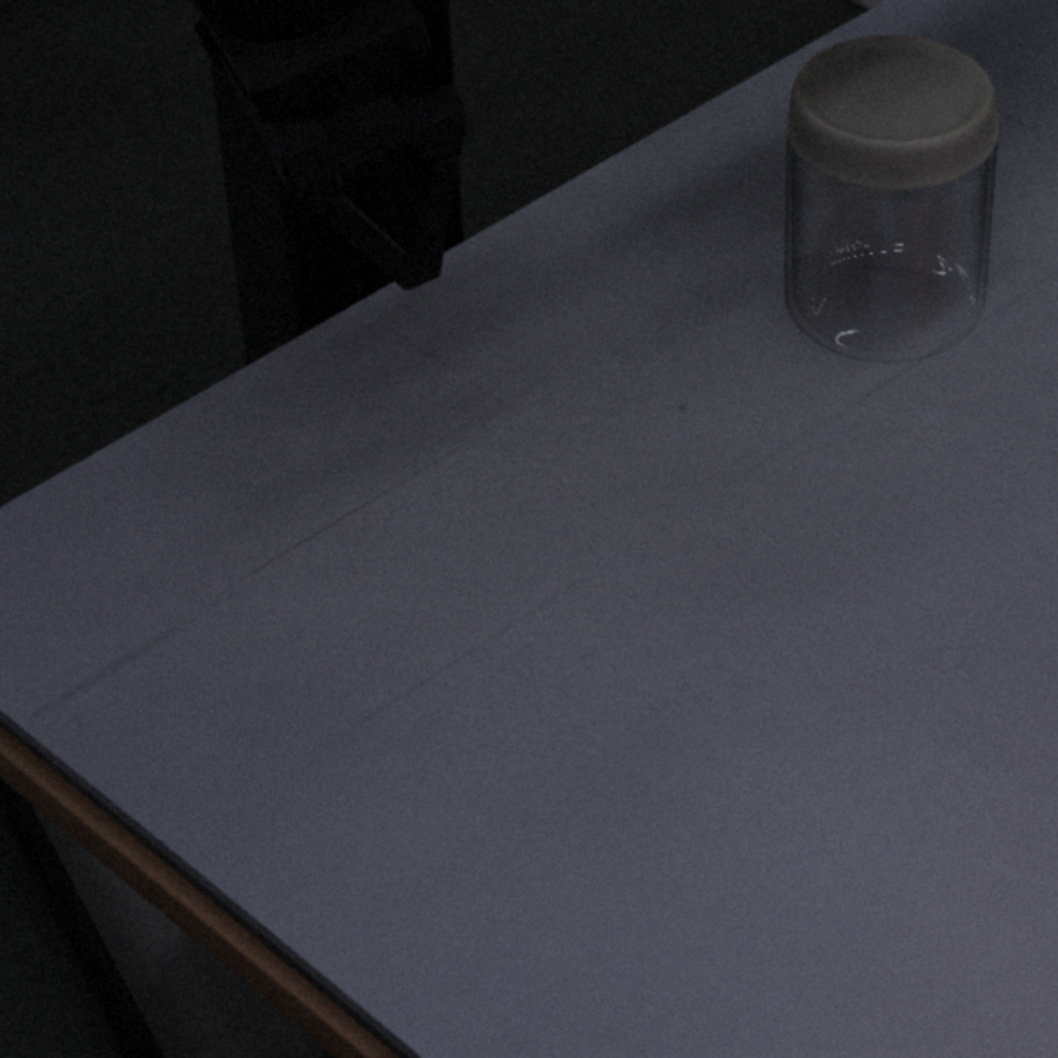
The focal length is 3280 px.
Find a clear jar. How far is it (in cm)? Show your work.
Pixel: (929, 260)
Edges: (784, 245), (988, 254)
Size in pixels = sqrt((988 - 784)^2 + (254 - 245)^2) = 204 px
Physical size: about 8.2 cm
Depth = focal length * physical size / size in pixels = 3280 * 8.2 / 204 = 131.8 cm
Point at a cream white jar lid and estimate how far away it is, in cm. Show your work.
Pixel: (864, 131)
Edges: (789, 112), (997, 112)
Size in pixels = 997 - 789 = 208 px
Physical size: about 8.2 cm
Depth = focal length * physical size / size in pixels = 3280 * 8.2 / 208 = 129.3 cm
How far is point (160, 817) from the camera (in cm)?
114.5
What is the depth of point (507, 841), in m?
1.14
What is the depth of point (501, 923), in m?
1.11
